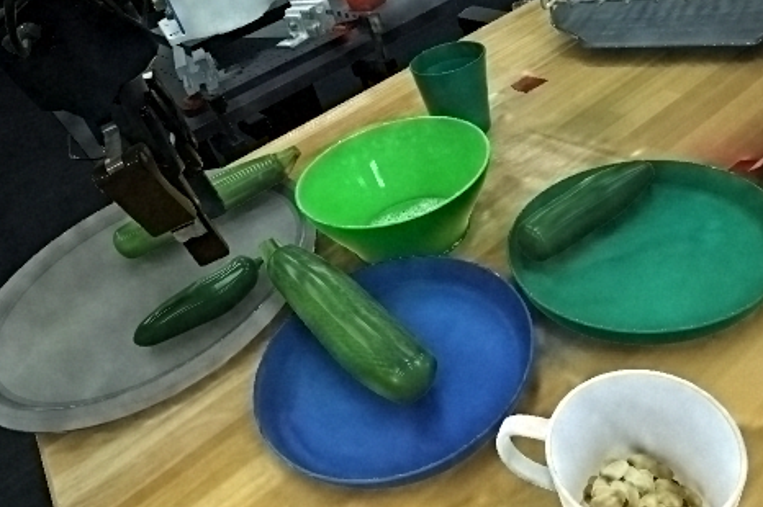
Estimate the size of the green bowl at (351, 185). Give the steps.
True span: about 15.0 cm
Opposite edges: (296, 203), (486, 179)
Apparent span = sqrt((486 - 296)^2 + (203 - 179)^2) = 192 px
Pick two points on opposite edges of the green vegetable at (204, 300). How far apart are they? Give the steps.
True span: about 10.9 cm
Opposite edges: (134, 343), (260, 267)
Apparent span = sqrt((260 - 134)^2 + (343 - 267)^2) = 147 px
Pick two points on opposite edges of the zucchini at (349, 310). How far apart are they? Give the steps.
True span: about 4.4 cm
Opposite edges: (321, 343), (366, 292)
Apparent span = sqrt((366 - 321)^2 + (343 - 292)^2) = 68 px
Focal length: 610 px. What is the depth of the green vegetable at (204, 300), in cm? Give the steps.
Distance = focal length * true span / apparent span = 610 * 10.9 / 147 = 45.2 cm
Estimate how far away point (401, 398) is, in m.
0.353
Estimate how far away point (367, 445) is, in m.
0.359
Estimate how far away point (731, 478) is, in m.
0.235
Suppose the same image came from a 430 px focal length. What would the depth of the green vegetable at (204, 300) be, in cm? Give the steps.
Distance = focal length * true span / apparent span = 430 * 10.9 / 147 = 31.9 cm
